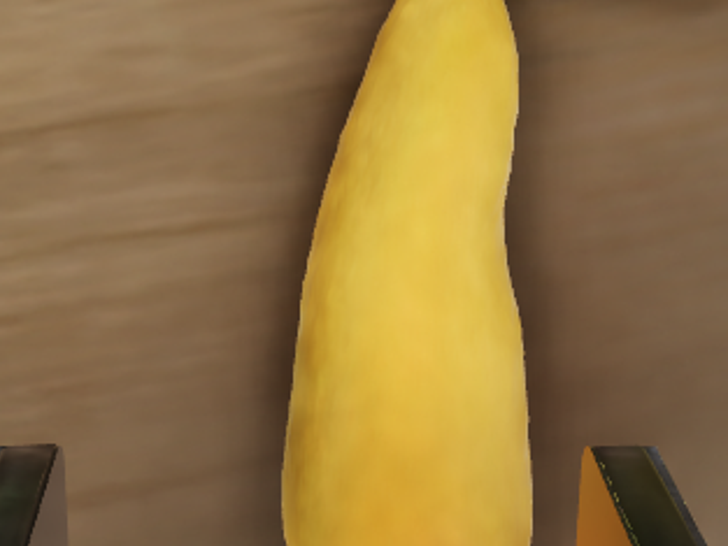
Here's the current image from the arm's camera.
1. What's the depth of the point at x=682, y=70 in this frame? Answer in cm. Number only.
22.7
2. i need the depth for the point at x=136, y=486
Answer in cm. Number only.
24.8
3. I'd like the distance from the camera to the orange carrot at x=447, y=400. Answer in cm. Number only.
21.3
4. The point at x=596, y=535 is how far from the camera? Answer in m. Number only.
0.150
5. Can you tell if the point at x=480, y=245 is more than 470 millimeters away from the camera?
No.
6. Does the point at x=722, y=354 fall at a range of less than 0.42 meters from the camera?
Yes.
